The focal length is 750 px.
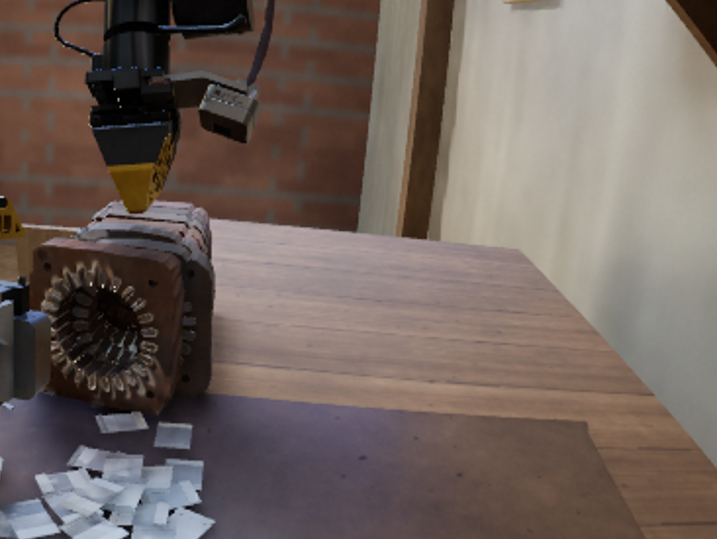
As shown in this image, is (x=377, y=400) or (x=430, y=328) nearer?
(x=377, y=400)

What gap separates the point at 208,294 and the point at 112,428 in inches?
4.90

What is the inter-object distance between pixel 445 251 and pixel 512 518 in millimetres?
712

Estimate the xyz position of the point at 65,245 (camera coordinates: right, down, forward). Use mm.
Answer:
(-213, -17, 516)

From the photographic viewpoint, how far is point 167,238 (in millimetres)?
579

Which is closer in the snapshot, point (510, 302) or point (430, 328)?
point (430, 328)

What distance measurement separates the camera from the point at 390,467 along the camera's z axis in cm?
52.2

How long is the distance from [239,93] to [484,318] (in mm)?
438

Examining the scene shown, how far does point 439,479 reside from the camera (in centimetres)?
51.4

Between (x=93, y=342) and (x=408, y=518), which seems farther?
(x=93, y=342)

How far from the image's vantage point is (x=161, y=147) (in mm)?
543

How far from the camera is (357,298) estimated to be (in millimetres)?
887

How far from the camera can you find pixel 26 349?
0.338m

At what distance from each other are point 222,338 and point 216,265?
0.245m

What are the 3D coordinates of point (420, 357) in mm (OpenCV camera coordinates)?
(61, 87, 734)

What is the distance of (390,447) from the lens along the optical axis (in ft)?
1.804

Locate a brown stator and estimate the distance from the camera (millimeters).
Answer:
(96, 263), 514 millimeters

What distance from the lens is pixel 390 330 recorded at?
79.9 centimetres
